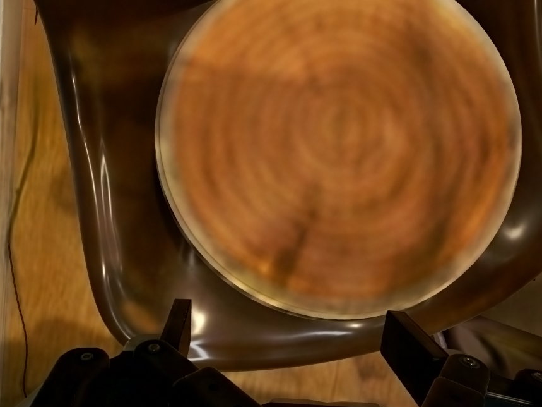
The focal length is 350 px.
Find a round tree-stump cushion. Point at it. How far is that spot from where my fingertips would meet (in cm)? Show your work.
Where the fingertips would meet: at (283, 312), depth ≈ 17.0 cm
Round tree-stump cushion: at (263, 177), depth ≈ 31.5 cm
Ahead = object depth - fingertip depth = 31.5 - 17.0 = 14.5 cm
Right of the fingertips ≈ 0.1 cm
Down from the fingertips ≈ -9.1 cm
Straight-line distance = sqrt(ahead^2 + right^2 + down^2) = sqrt(14.5^2 + 0.1^2 + (-9.1)^2) = 17.1 cm
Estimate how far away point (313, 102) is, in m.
0.32
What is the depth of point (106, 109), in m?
0.37
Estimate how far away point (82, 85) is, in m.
0.35
